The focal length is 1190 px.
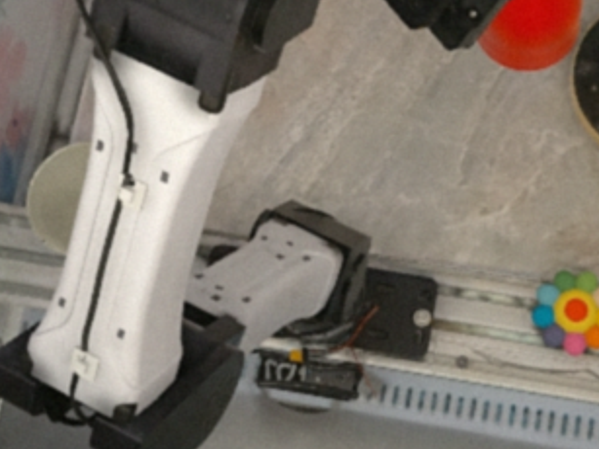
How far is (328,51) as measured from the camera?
3.551 feet

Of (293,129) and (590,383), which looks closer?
(590,383)

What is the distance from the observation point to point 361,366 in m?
1.008

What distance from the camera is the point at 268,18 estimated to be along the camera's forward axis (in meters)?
0.488

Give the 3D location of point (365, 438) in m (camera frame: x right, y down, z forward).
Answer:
(0.056, 0.179, 0.994)

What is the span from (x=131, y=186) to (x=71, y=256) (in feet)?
0.186

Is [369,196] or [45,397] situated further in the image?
[369,196]

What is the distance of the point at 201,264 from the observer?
3.456 feet

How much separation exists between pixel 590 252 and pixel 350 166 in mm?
224

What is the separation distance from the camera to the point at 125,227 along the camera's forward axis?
1.770 feet

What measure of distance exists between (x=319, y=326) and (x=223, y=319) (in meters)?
0.284

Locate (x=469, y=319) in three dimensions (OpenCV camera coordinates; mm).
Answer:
(145, 81, 1007)

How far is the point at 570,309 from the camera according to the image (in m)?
0.974

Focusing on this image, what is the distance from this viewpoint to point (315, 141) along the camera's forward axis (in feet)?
3.491

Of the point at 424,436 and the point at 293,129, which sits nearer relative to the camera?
the point at 424,436

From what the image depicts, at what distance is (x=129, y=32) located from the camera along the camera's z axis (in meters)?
0.503

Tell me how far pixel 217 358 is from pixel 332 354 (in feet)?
1.243
